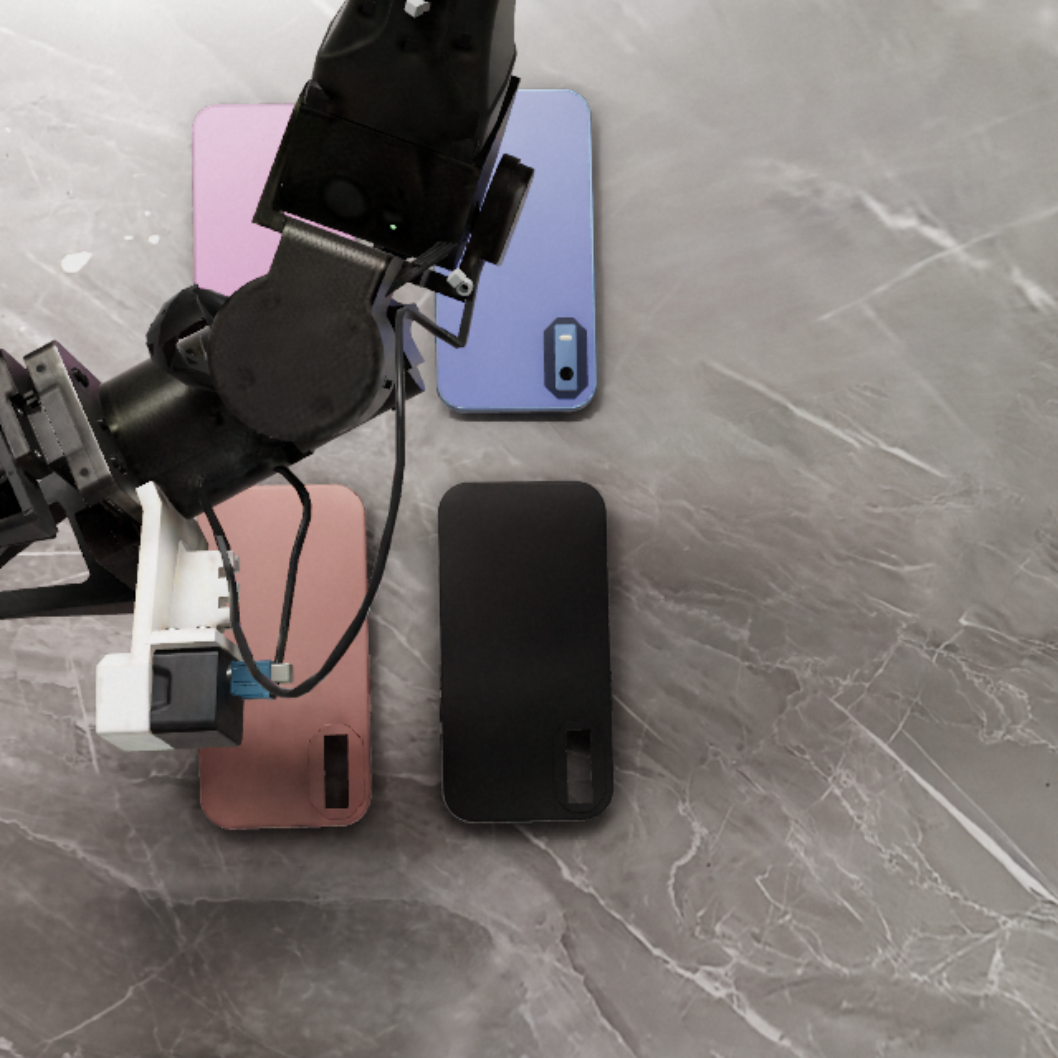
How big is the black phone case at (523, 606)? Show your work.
Actual size ≈ 15.0 cm
Edges: (521, 481), (528, 821)
Size in the image = √((528 - 521)² + (821 - 481)²) = 340 px
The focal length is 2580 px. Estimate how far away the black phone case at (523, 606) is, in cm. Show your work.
Depth = focal length × actual size / size in the image = 2580 × 15.0 / 340 = 113.8 cm
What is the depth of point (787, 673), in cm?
115.4
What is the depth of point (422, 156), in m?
0.905
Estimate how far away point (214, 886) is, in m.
1.125
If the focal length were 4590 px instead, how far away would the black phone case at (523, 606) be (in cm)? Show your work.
Depth = focal length × actual size / size in the image = 4590 × 15.0 / 340 = 202.5 cm
